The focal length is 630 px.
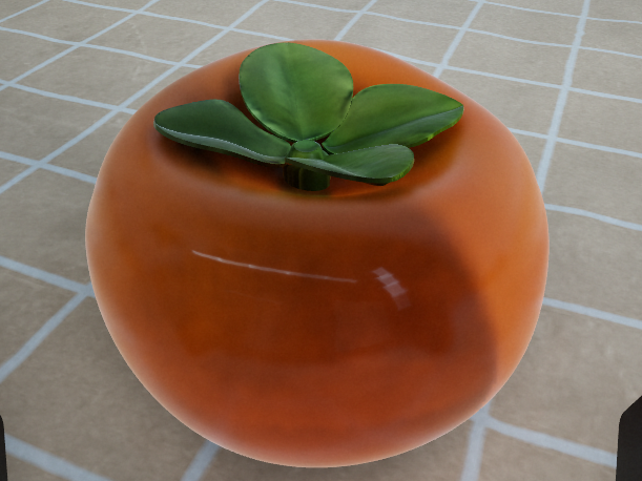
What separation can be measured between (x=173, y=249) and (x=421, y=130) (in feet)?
0.15

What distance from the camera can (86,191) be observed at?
0.18 meters

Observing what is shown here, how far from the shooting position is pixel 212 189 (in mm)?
87

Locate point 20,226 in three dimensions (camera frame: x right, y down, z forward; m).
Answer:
(-0.080, -0.004, 0.170)

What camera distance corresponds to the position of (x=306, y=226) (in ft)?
0.26

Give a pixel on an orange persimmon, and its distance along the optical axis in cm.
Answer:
[225,248], 7.9 cm

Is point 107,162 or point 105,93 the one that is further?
point 105,93

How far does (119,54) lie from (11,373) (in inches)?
6.32

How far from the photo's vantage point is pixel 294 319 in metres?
0.08

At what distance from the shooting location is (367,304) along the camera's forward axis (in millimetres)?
77

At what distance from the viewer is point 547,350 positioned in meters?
0.14

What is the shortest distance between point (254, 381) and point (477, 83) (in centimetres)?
18.8

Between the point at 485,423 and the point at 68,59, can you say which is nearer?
the point at 485,423

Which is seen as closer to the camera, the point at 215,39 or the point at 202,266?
the point at 202,266

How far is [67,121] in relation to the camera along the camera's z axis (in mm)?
215

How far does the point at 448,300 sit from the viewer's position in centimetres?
8.1

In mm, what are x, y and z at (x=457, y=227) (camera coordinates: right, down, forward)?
(18, -2, 83)

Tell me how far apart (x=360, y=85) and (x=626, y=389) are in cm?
8.3
